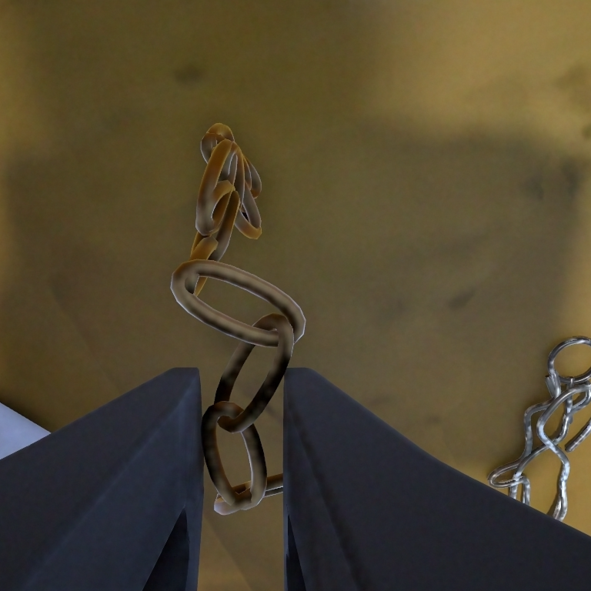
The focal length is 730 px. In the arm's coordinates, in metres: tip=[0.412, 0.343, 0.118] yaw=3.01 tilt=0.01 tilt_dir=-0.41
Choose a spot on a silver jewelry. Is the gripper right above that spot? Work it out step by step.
Silver jewelry: at (562, 509)
Spot straight below the gripper: (260, 205)
Offset right in the picture ≈ 0.069 m
Offset up in the picture ≈ -0.072 m
Picture right, in the arm's axes = (cos(yaw), sin(yaw)) = (cos(3.01), sin(3.01)) = (-0.991, 0.131)
Picture up, in the arm's axes = (-sin(yaw), cos(yaw)) = (-0.131, -0.991)
Move = offset right × picture right + offset up × picture up = 0.069 × (-0.991, 0.131) + (-0.072) × (-0.131, -0.991) = (-0.059, 0.080) m
Target = tip + move = (0.412, 0.343) + (-0.059, 0.080) = (0.353, 0.423) m
Distance to move = √((-0.059)² + 0.080²) = 0.099 m
Lined up (within 0.02 m)? 0.099 ≥ 0.02, so no
